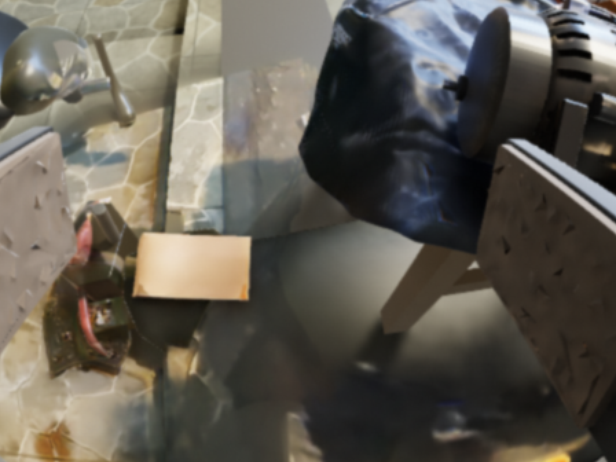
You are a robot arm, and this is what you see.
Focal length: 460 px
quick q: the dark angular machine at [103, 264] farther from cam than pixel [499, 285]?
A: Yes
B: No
A: Yes
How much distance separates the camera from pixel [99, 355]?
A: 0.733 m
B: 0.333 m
A: 0.733 m
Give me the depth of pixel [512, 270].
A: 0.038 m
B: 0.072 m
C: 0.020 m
B: 0.072 m
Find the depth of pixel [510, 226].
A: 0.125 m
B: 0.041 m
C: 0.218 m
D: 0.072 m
D: 0.072 m
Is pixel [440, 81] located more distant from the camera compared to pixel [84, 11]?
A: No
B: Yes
A: No
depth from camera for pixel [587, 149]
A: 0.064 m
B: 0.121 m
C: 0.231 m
C: 0.231 m
